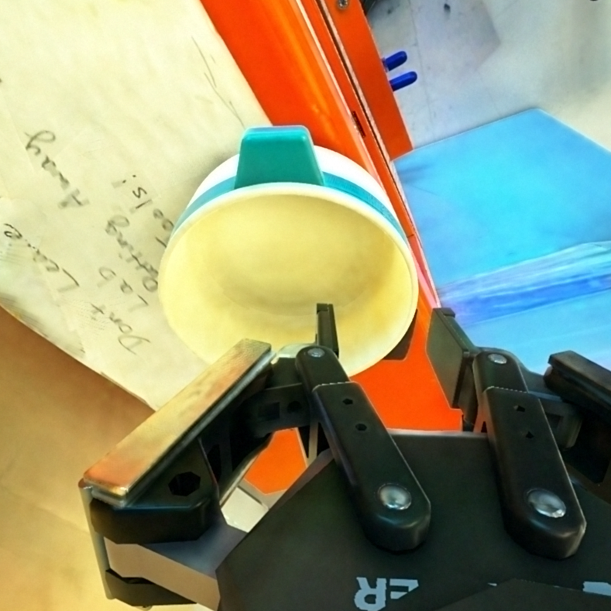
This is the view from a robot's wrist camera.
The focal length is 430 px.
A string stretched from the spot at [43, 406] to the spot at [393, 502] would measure 37.8 centimetres.
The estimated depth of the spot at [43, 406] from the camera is 35.9 centimetres.
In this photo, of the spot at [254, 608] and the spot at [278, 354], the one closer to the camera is the spot at [254, 608].
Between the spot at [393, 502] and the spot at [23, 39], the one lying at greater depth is the spot at [23, 39].
